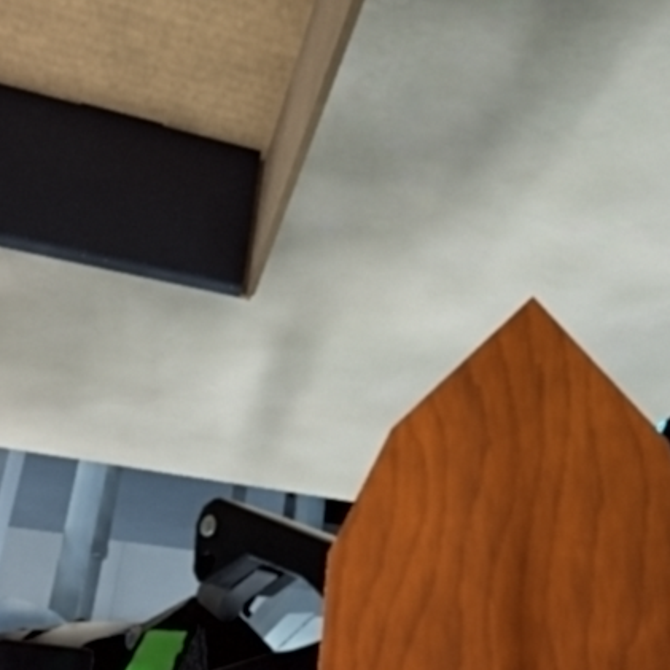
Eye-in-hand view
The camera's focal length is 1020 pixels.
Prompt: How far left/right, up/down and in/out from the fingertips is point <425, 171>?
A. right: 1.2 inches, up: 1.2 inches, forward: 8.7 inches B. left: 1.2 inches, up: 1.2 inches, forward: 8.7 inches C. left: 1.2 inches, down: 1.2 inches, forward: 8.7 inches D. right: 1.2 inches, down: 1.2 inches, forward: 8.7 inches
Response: B

